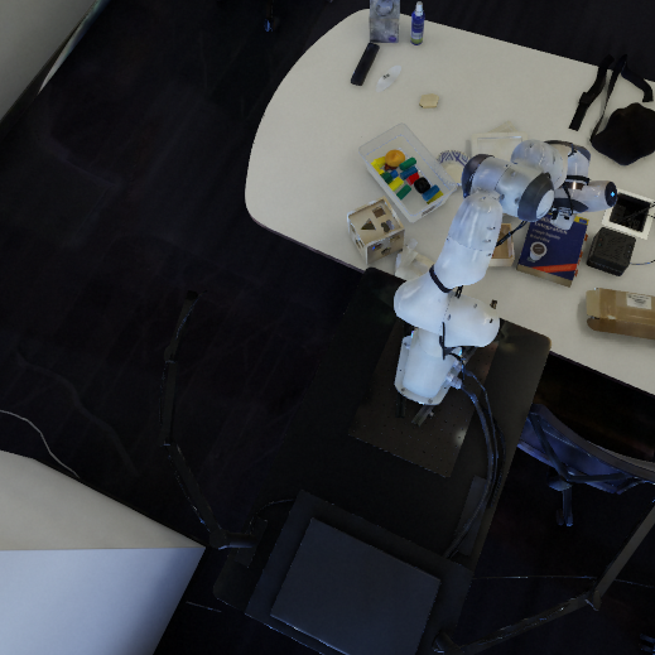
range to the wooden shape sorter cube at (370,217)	2.1 m
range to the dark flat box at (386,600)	1.6 m
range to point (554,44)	3.3 m
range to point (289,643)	2.5 m
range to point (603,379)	2.3 m
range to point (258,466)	2.7 m
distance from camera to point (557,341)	2.0 m
